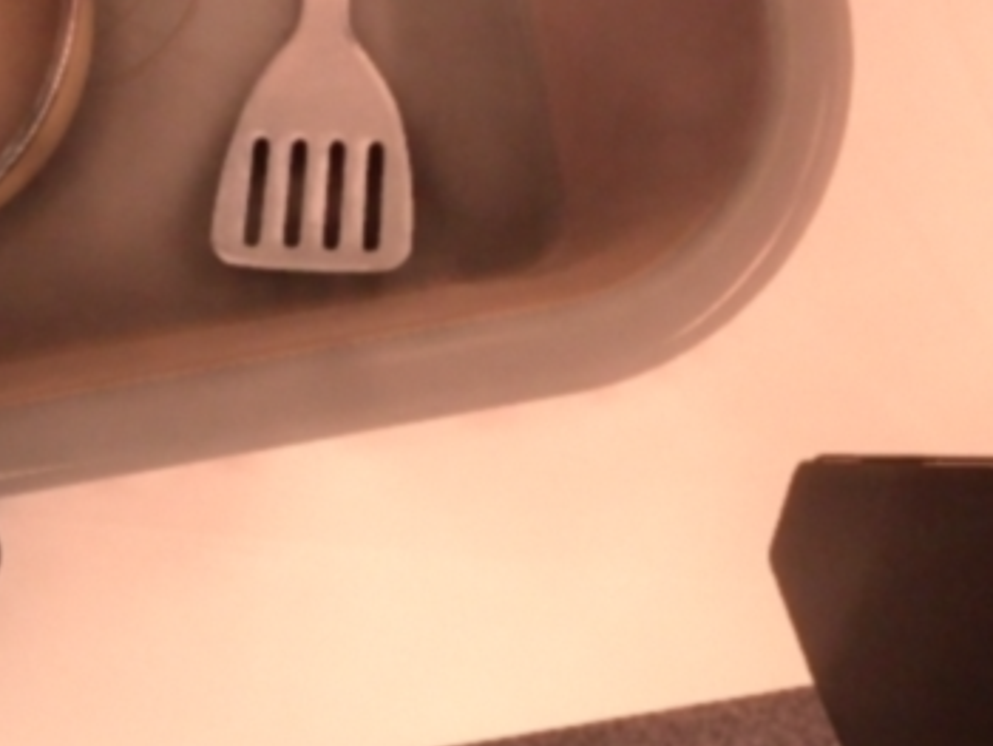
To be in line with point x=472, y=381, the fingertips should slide one centimetre right.
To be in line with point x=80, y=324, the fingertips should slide six centimetres left.
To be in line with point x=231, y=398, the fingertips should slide two centimetres left.
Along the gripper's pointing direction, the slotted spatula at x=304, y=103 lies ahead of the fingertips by thirteen centimetres.
